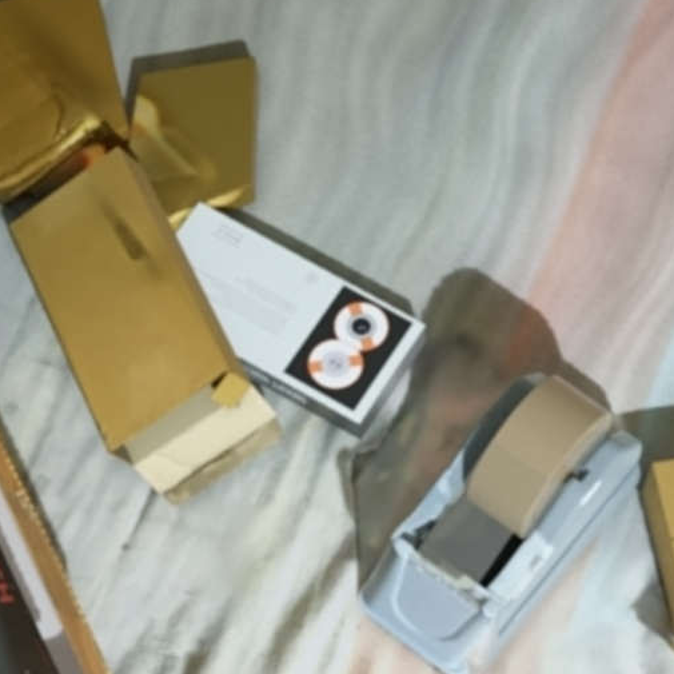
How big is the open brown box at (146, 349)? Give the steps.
Real size: about 25.0 cm
Opposite edges: (59, 188), (217, 480)
Size in the image = sqrt((217 - 59)^2 + (480 - 188)^2) = 332 px
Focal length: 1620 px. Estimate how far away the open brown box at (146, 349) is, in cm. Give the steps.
Depth = focal length * real size / size in the image = 1620 * 25.0 / 332 = 122.0 cm
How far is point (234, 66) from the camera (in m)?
1.274
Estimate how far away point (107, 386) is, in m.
1.142
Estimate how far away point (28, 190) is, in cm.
124.3
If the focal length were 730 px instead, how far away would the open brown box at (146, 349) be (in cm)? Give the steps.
Depth = focal length * real size / size in the image = 730 * 25.0 / 332 = 55.0 cm
